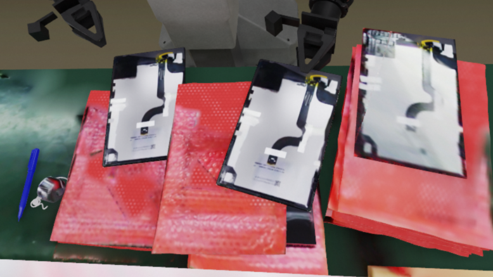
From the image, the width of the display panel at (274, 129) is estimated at 15.3 cm.
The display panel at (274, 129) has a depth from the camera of 66.8 cm.
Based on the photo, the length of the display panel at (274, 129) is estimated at 23.9 cm.
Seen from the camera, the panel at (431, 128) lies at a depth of 61.1 cm.
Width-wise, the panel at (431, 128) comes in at 15.6 cm.
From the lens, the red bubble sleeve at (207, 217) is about 61.7 cm away.
